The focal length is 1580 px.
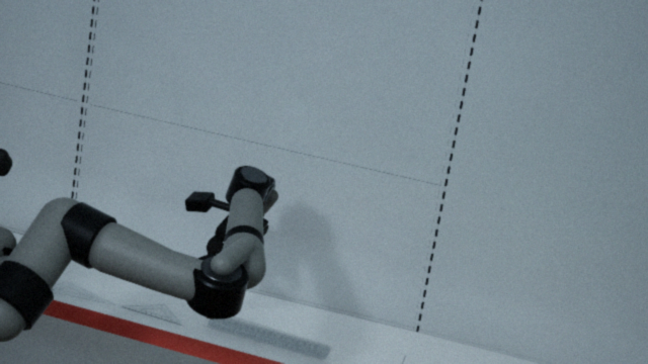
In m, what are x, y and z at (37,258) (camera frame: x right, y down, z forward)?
(-0.432, 0.115, 2.380)

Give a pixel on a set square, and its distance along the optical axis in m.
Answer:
(167, 311), 2.877 m

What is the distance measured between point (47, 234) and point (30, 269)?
0.067 m

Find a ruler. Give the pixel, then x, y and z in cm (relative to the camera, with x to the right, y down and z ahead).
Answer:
[237, 323], at (-15.7, 25.6, 286.3)

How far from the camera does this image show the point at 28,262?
2374mm

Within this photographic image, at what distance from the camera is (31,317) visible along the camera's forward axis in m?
2.356

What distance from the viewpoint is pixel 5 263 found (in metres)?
2.375

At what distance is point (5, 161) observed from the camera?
236.2 cm

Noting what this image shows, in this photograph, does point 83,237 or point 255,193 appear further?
point 255,193

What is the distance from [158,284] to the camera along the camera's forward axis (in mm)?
2392

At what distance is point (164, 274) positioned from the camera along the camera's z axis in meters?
2.384

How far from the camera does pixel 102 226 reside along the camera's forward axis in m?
2.411

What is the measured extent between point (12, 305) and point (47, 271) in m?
0.080

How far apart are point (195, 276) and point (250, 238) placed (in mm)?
125

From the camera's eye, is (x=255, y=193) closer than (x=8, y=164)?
No

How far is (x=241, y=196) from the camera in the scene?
2.590m

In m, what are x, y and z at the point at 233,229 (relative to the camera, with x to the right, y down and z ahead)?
(-0.144, 0.075, 2.510)

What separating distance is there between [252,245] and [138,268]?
18.3 cm
